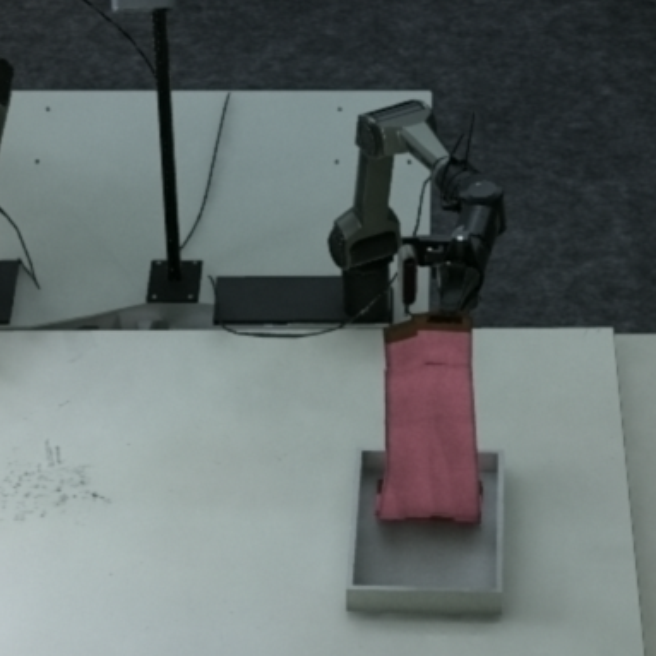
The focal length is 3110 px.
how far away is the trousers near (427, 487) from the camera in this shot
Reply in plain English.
In camera coordinates, the trousers near (427, 487) has a depth of 13.6 ft.

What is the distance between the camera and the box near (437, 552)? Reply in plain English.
The box near (437, 552) sits 13.7 ft from the camera.

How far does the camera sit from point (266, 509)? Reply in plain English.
The range from the camera to point (266, 509) is 14.0 ft.

